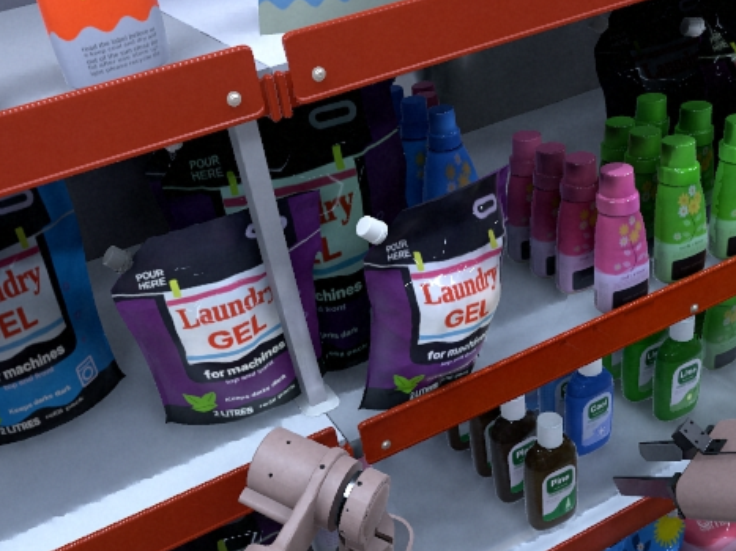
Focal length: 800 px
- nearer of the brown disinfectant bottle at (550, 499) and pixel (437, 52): pixel (437, 52)
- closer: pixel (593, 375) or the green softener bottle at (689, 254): green softener bottle at (689, 254)
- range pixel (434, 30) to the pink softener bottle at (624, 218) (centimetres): 32.4
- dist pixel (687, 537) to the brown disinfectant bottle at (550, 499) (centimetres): 34.7
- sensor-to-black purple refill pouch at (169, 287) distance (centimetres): 73.6
